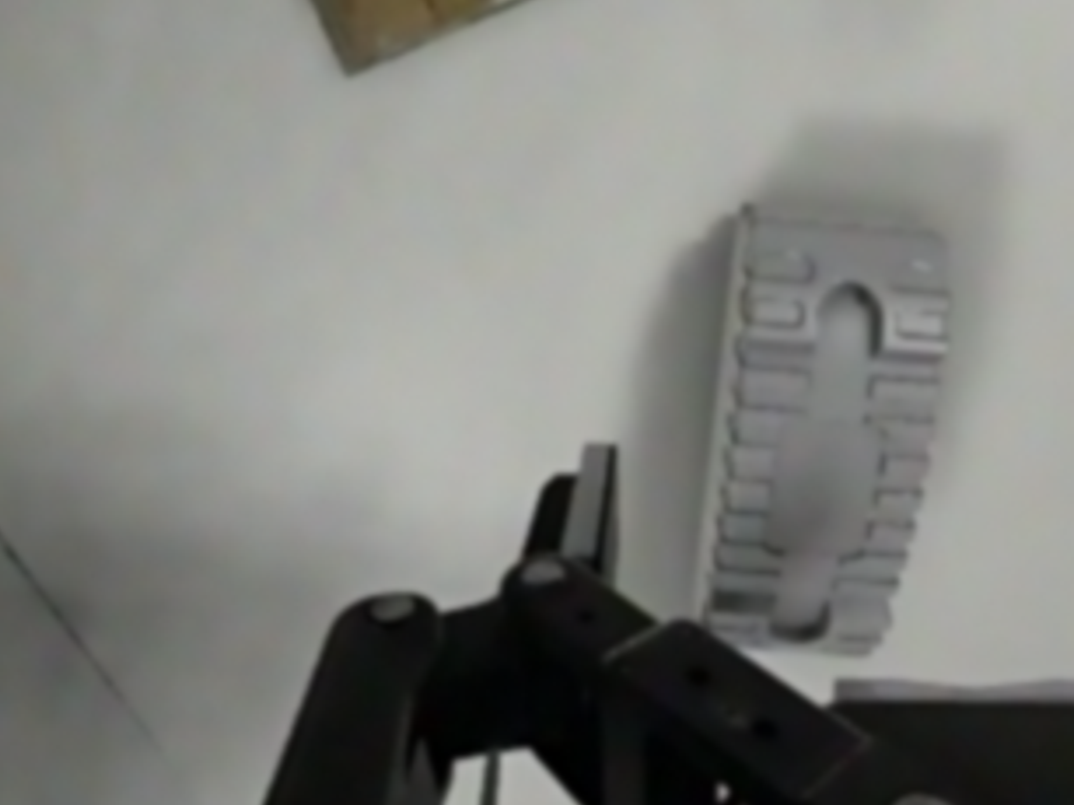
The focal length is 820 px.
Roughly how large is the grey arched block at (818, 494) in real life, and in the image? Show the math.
Actual span ≈ 13.3 cm
Opposite edges: (800, 654), (852, 210)
Apparent span = √((852 - 800)² + (654 - 210)²) = 447 px
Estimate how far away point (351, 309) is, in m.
0.262
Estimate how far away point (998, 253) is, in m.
0.252
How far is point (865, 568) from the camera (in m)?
0.232
